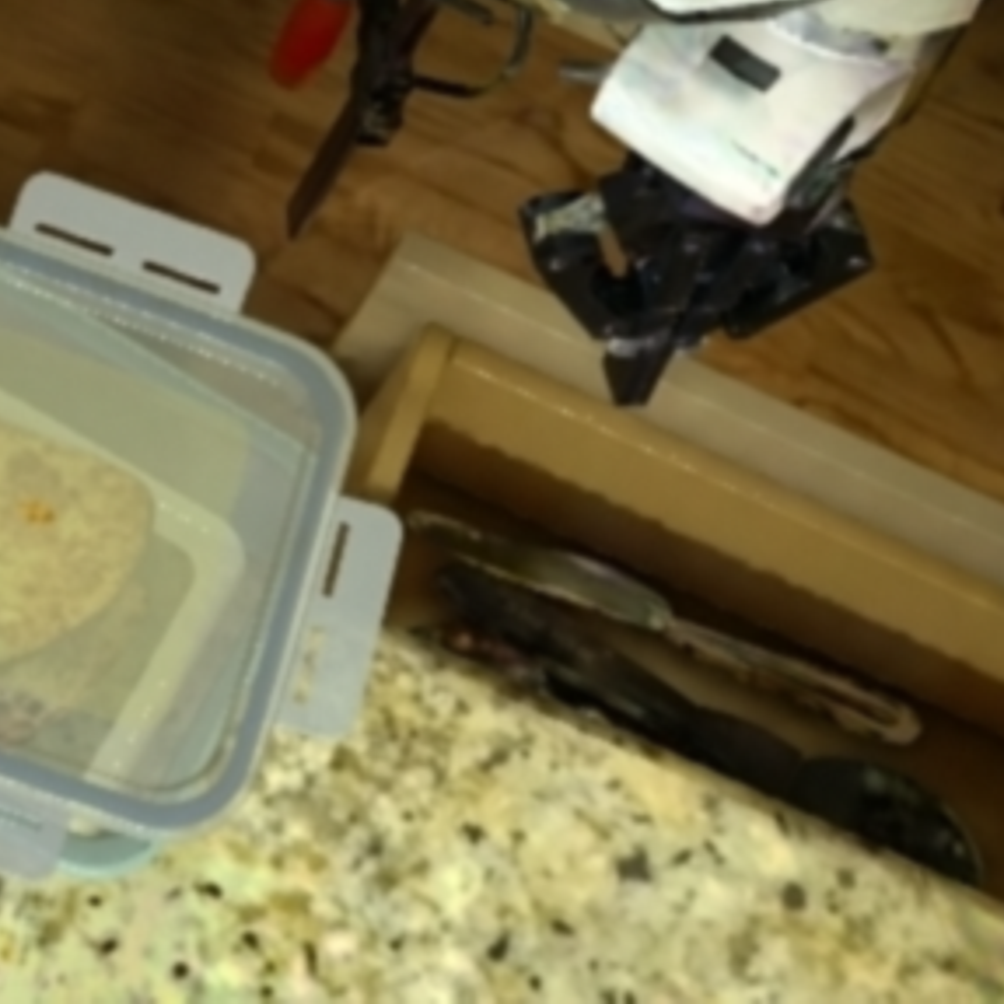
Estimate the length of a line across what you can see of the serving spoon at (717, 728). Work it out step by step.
Physical size ≈ 24.6 cm
Edge pixels: (441, 594), (979, 855)
Size in pixels = √((979 - 441)² + (855 - 594)²) = 598 px
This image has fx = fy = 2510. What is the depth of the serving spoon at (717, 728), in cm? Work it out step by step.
Distance from the camera = focal length × physical size / size in pixels = 2510 × 24.6 / 598 = 103.3 cm
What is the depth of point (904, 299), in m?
2.054
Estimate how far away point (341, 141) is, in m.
1.122
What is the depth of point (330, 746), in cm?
82.9
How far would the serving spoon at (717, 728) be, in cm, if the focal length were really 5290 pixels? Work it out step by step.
Distance from the camera = focal length × physical size / size in pixels = 5290 × 24.6 / 598 = 217.6 cm
